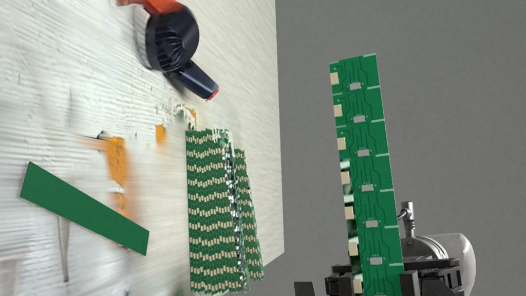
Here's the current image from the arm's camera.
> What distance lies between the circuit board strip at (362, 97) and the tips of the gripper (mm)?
150 mm
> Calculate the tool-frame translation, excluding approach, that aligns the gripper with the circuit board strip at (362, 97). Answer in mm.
23 mm to the right, then 79 mm up
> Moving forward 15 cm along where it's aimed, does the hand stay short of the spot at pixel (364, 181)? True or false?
false
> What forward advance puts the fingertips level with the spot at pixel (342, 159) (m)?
0.120 m
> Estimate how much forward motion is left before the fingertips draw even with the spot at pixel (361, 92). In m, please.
0.127 m
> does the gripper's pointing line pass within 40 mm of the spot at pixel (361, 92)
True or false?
false
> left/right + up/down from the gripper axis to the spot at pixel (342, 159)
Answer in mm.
10 mm to the right, then 40 mm up
